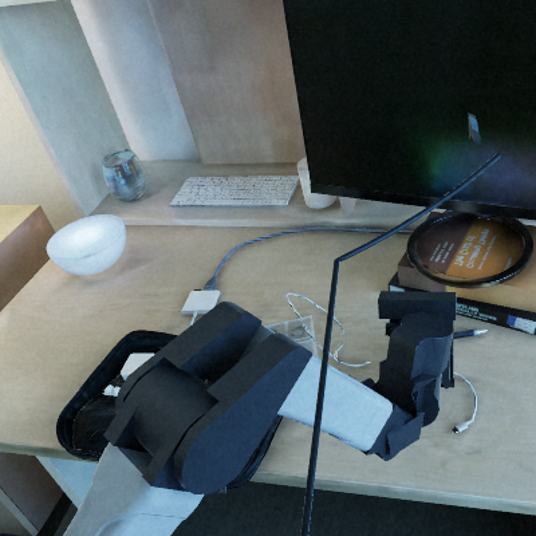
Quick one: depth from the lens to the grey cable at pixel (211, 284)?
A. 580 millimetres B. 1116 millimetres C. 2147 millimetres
B. 1116 millimetres
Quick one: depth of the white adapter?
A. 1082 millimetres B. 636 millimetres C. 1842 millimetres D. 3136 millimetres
A. 1082 millimetres
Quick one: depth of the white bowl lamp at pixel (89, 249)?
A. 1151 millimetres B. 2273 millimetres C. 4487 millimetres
A. 1151 millimetres
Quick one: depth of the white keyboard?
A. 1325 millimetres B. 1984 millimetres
A. 1325 millimetres
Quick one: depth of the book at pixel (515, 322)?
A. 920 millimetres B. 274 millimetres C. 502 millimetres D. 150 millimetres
A. 920 millimetres
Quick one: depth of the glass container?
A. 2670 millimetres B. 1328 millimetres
B. 1328 millimetres
